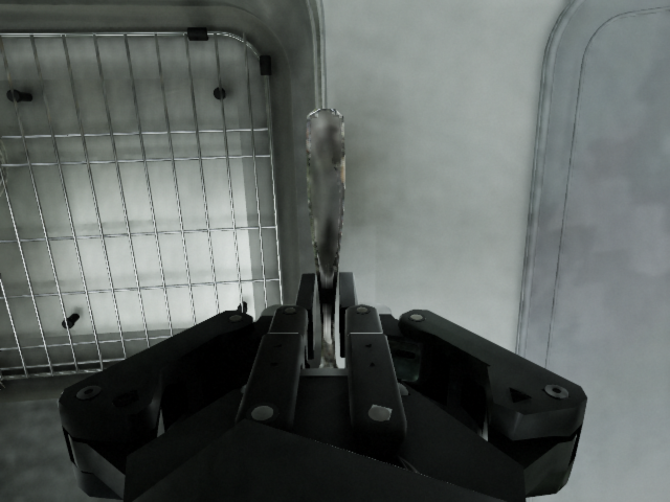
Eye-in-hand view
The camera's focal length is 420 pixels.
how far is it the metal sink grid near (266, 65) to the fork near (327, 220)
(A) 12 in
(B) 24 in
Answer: (A) 12 in
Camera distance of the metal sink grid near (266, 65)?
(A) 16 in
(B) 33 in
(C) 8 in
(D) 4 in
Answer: (A) 16 in
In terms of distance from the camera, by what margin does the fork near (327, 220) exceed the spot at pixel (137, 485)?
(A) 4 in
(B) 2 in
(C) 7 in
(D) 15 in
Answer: (A) 4 in
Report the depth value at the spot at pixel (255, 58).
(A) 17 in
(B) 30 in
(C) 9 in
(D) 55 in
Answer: (A) 17 in
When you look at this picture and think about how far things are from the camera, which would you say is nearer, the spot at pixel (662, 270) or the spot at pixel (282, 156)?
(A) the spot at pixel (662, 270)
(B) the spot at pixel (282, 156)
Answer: (A) the spot at pixel (662, 270)
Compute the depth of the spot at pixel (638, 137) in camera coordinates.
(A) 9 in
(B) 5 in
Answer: (A) 9 in
